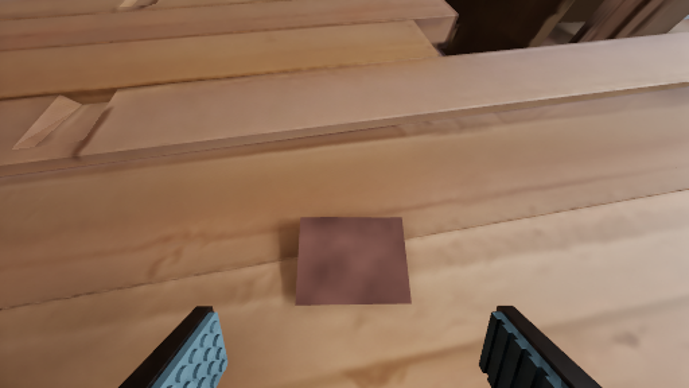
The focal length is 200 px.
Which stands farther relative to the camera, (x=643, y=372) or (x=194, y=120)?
(x=194, y=120)

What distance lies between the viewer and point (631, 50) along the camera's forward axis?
9.95 inches

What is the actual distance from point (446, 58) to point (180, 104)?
11.80 inches

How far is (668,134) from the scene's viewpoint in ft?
0.590

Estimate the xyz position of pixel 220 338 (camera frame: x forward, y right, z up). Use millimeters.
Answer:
(62, -38, -44)

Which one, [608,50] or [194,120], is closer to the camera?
[194,120]

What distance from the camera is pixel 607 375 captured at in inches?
3.89

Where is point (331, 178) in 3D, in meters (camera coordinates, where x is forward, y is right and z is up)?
(0.159, -0.010, 0.012)

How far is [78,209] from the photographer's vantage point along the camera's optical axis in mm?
147

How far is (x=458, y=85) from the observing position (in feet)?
0.719

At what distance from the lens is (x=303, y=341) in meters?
0.107

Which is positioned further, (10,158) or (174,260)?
(10,158)

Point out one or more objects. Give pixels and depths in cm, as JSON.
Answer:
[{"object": "wooden plank", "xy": [105, 31], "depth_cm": 29.3}]

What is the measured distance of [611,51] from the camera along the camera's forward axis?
251mm

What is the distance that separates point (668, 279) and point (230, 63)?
0.405 meters

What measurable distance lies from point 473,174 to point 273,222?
154 mm

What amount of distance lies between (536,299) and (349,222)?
114mm

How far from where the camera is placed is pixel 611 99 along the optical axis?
20.5cm
